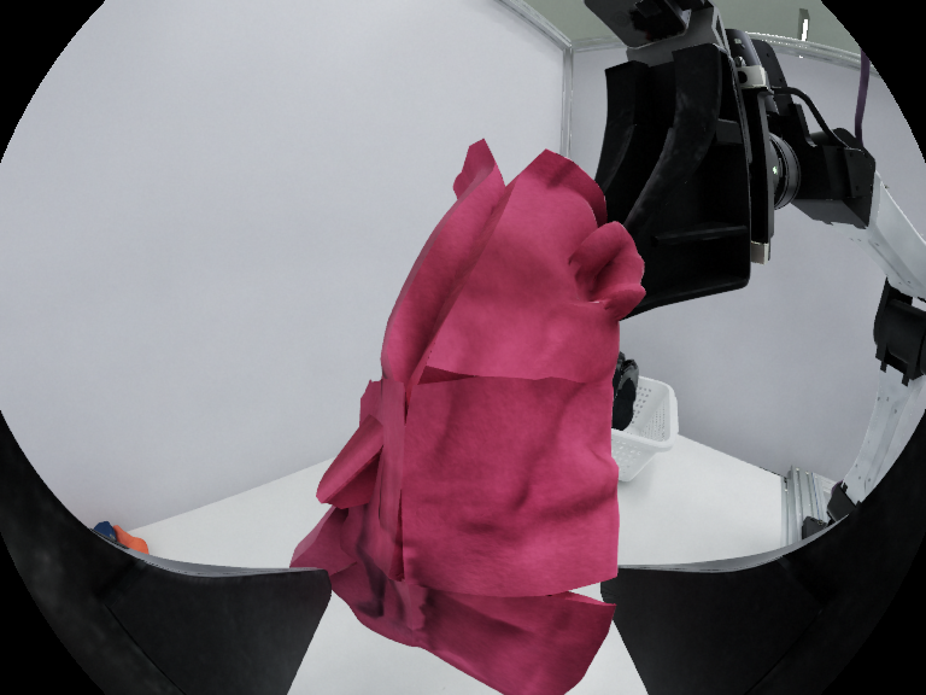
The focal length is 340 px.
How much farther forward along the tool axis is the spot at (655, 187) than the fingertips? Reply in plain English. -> 0.032 metres forward.
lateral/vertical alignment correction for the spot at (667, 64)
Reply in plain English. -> Needs 0.091 metres to the right and 0.197 metres up to point at the spot at (667, 64).
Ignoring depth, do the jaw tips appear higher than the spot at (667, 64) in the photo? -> No.
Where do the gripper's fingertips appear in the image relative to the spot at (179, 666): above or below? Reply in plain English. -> The gripper's fingertips appear above the spot at (179, 666) in the image.
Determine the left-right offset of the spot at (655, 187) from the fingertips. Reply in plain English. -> 0.066 metres to the right to line up with the spot at (655, 187).
